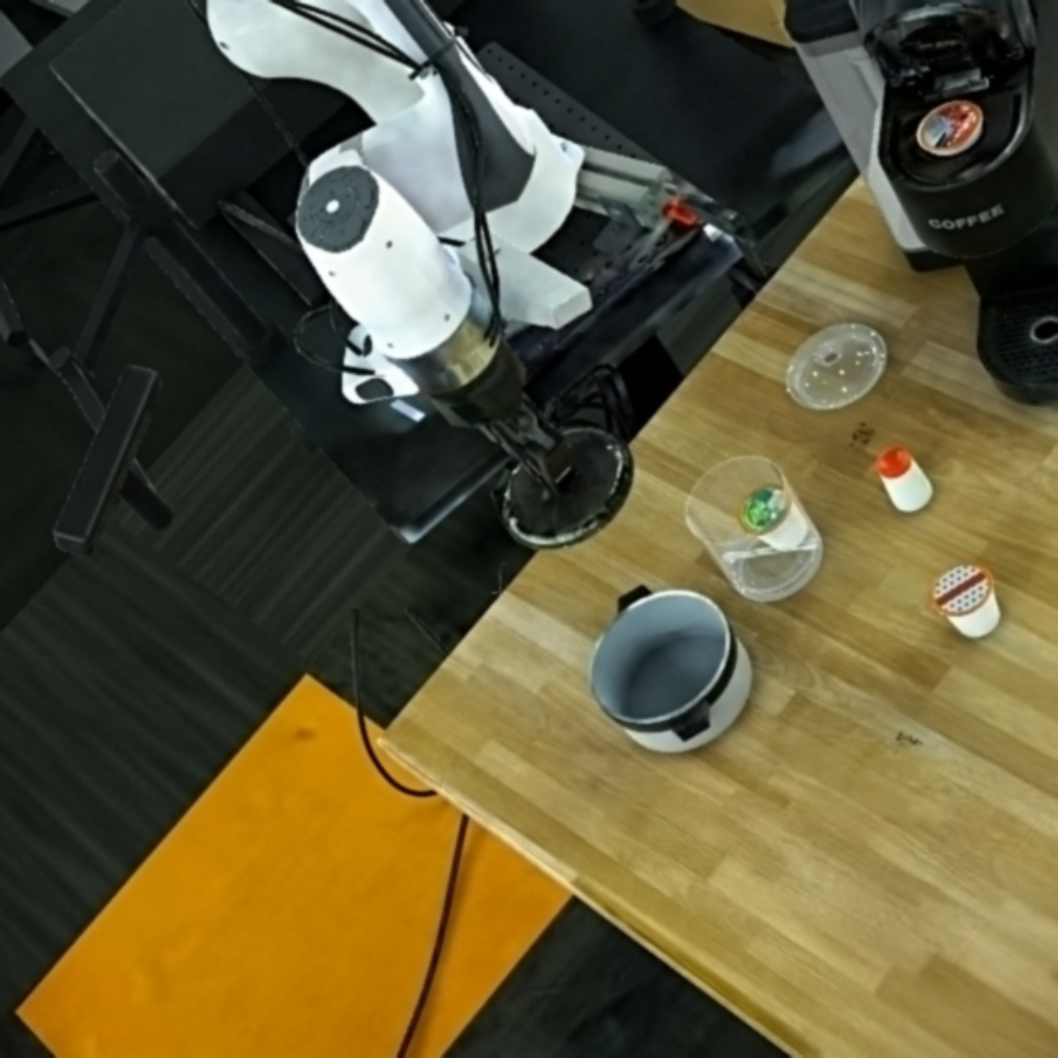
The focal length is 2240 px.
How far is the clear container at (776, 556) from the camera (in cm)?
186.4
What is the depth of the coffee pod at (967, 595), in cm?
176.8
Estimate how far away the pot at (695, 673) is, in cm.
183.4
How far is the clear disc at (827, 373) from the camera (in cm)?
202.5
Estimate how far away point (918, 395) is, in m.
1.94
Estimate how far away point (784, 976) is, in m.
1.67
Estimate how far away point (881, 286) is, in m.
2.03
